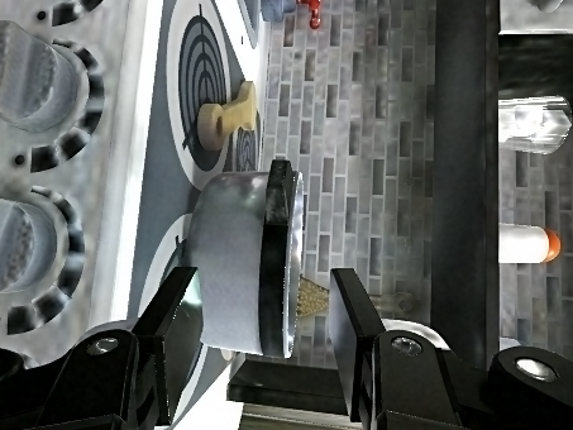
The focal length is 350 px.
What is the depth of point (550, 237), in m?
0.278
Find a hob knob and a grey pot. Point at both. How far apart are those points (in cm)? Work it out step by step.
Hob knob: pixel (22, 233), depth ≈ 14.3 cm
Grey pot: pixel (240, 286), depth ≈ 18.2 cm
Gap across the image ≈ 9.0 cm
Depth gap = 18.2 - 14.3 = 3.9 cm
Straight-line distance = sqrt(gap across the image^2 + depth gap^2) = sqrt(9.0^2 + 3.9^2) = 9.8 cm
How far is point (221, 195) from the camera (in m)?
0.201
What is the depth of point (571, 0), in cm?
27.7
